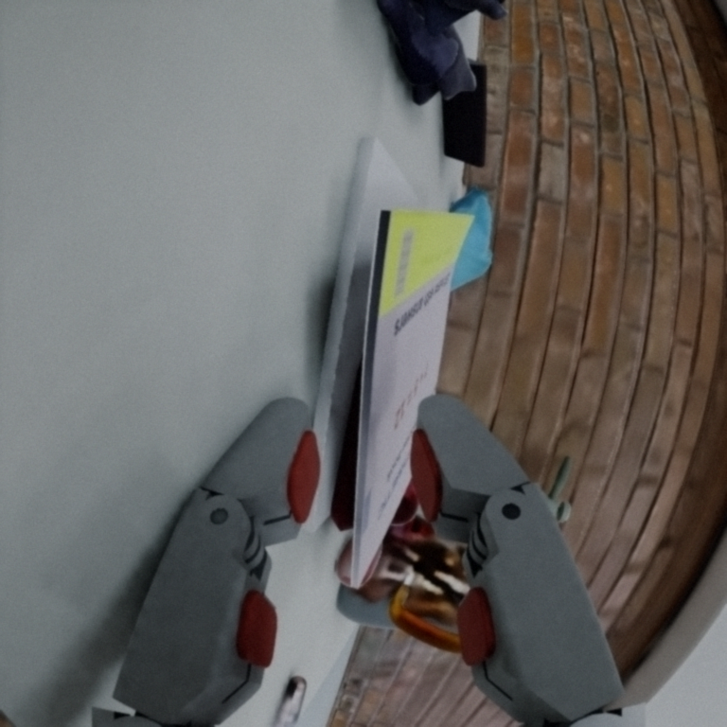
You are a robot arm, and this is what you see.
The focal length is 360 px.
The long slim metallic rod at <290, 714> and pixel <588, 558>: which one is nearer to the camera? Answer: The long slim metallic rod at <290, 714>
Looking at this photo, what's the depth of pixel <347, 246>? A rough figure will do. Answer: 17 centimetres
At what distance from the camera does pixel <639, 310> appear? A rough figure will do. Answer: 48 centimetres
